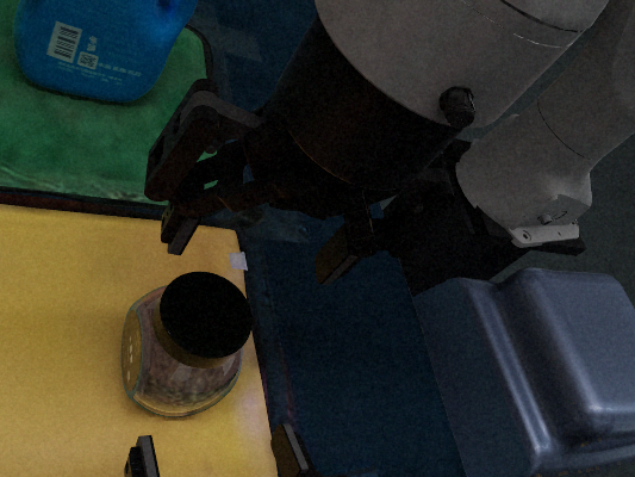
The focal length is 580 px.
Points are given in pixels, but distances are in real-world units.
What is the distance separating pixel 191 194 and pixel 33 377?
226 millimetres

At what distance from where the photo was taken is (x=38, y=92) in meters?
0.548

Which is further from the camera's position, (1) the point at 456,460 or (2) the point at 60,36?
(1) the point at 456,460

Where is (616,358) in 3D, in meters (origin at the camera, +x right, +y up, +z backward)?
(0.371, -0.148, -0.715)

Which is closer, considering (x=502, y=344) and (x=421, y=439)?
(x=421, y=439)

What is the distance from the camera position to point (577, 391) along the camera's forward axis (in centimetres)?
66.8

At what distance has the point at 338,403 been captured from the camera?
0.523m

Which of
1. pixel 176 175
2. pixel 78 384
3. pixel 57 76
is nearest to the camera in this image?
pixel 176 175

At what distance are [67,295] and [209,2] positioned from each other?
0.474 metres

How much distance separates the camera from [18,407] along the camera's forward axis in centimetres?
39.5

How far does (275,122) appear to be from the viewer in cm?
24.3

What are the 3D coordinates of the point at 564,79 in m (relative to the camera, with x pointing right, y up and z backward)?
(0.292, 0.188, -0.684)

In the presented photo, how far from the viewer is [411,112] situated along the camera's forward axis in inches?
8.08

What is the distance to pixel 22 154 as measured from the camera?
50.3cm

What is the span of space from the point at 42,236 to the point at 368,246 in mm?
293

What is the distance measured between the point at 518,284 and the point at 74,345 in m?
0.539

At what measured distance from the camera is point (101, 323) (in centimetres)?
45.4
